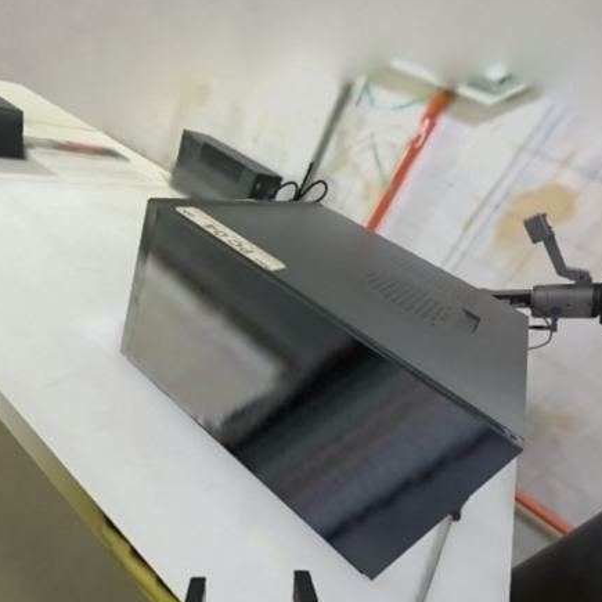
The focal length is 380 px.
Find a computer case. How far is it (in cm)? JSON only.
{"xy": [404, 435], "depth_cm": 25.5}
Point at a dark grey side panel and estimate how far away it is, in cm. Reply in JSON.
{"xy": [454, 313], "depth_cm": 37.7}
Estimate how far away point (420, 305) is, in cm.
35.9
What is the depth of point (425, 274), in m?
0.462
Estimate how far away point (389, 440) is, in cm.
26.3
